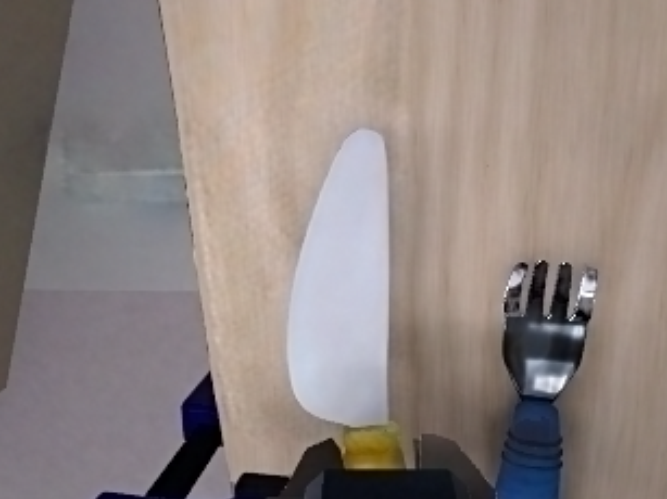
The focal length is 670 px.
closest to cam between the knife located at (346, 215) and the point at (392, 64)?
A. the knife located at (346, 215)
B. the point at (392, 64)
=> A. the knife located at (346, 215)
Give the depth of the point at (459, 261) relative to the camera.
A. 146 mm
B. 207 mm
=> B. 207 mm
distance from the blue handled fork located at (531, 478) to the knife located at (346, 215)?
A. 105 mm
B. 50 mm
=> A. 105 mm
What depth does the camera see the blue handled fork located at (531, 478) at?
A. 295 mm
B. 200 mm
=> B. 200 mm
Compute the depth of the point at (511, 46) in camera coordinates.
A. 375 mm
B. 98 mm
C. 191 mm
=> C. 191 mm
